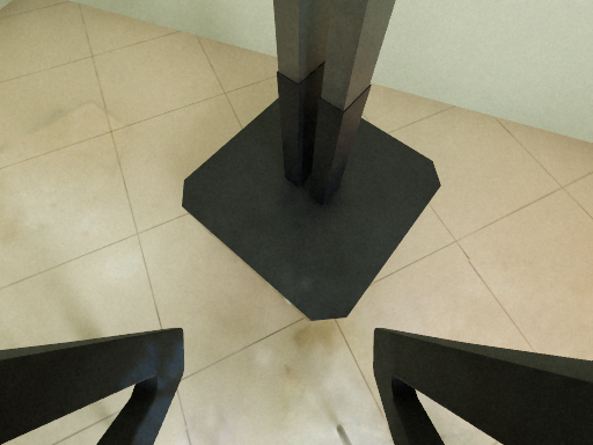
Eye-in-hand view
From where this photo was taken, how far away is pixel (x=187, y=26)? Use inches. About 53.3 inches.
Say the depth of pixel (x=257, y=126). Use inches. About 32.9 inches.
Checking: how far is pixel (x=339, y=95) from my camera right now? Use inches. About 15.2 inches.
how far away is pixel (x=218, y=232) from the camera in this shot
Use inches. About 27.6 inches.
